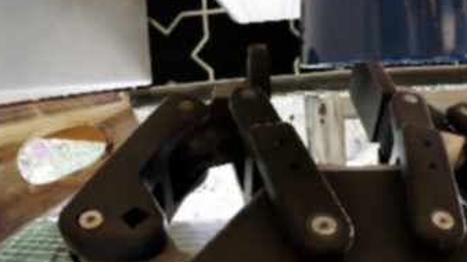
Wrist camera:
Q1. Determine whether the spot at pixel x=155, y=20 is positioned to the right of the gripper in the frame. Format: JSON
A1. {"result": false}

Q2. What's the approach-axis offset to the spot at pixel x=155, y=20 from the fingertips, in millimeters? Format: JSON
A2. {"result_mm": 355}

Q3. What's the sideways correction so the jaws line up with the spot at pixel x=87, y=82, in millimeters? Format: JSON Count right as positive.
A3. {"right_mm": -132}

